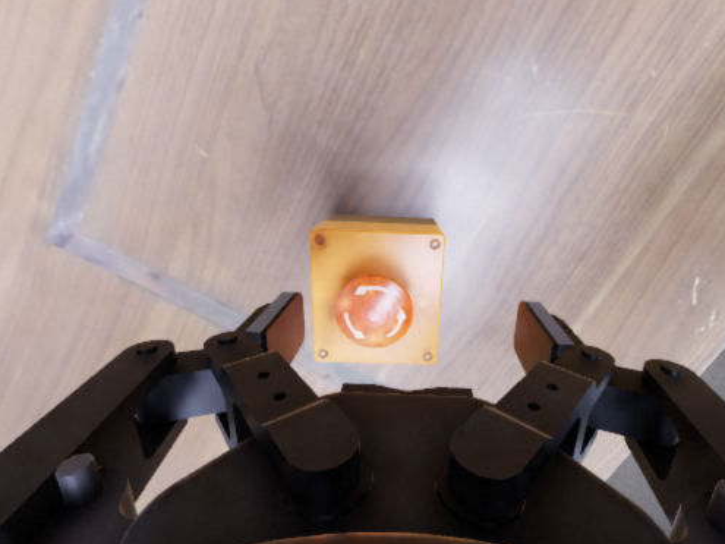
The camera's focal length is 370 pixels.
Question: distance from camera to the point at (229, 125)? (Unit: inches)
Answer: 9.8 inches

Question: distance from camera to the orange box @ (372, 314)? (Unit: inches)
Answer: 7.2 inches

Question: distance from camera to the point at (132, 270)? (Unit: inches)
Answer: 11.2 inches

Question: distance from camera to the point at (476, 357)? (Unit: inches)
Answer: 10.7 inches

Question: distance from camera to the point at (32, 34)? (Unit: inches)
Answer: 9.8 inches

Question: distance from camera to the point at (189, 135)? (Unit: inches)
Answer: 10.0 inches

